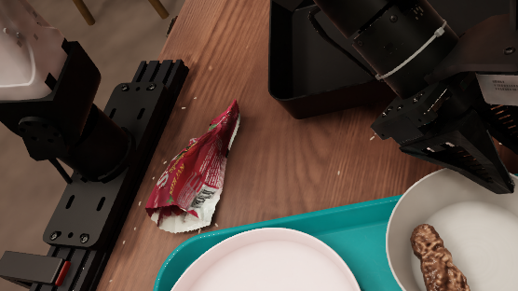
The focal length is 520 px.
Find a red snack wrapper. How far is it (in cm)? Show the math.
Location: (186, 183)
Endpoints: (170, 232), (216, 117)
Span in the image = sqrt((216 - 170)^2 + (232 - 117)^2) = 124 px
Physical span ≈ 13.5 cm
Depth = focal length * physical span / span in the image = 520 * 13.5 / 124 = 56.6 cm
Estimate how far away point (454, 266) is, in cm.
39.3
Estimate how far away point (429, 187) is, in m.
0.412
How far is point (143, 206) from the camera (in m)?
0.549
